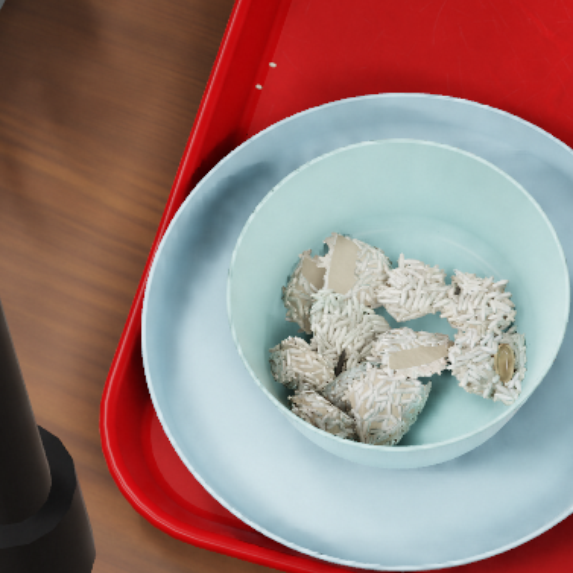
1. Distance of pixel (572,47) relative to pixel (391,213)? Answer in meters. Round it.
around 0.1 m
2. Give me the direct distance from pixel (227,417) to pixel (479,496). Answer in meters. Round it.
around 0.1 m
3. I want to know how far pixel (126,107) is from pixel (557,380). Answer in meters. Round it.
around 0.2 m
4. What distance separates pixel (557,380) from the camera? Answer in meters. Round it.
around 1.4 m
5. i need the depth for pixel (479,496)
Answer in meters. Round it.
around 1.4 m
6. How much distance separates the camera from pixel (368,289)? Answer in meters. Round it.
around 1.4 m
